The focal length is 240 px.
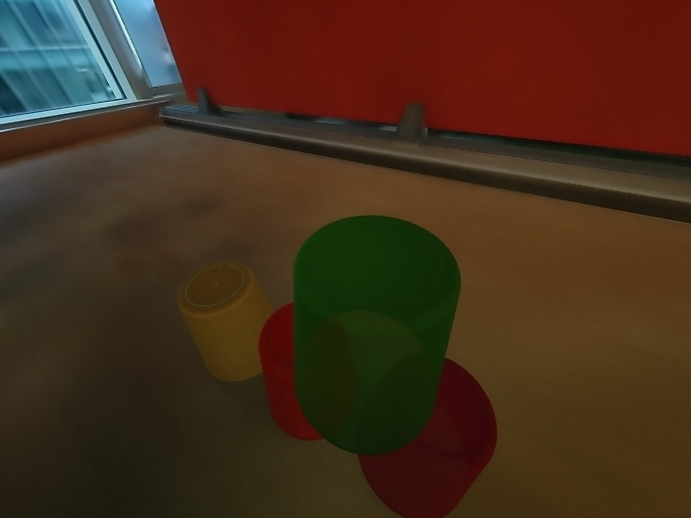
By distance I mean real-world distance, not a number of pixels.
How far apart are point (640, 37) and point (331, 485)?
621 mm

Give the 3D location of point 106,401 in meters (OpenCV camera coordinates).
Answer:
(-0.199, 0.117, 0.196)

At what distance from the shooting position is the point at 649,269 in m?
0.312

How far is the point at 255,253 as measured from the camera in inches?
13.09

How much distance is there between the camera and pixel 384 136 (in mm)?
568

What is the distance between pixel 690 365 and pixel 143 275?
0.565 meters

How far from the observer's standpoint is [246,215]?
1.329 ft

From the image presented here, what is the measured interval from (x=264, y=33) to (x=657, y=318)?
0.829 m

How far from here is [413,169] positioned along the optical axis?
55.8cm

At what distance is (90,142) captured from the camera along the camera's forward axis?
0.720 meters

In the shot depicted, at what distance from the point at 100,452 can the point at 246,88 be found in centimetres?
79.9

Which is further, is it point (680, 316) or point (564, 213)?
point (564, 213)

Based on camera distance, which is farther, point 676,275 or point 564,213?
point 564,213

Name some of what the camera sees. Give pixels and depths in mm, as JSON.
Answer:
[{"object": "green plastic cup", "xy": [382, 333], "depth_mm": 63}, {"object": "yellow plastic cup", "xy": [222, 295], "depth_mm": 172}, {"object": "dark red plastic cup", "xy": [444, 449], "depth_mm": 111}]

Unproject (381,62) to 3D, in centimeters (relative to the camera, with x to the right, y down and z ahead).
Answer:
(6.9, -39.6, 47.9)

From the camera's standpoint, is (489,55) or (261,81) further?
(261,81)

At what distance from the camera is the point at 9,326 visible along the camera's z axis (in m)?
0.246

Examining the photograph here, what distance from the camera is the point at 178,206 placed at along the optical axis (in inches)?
16.87
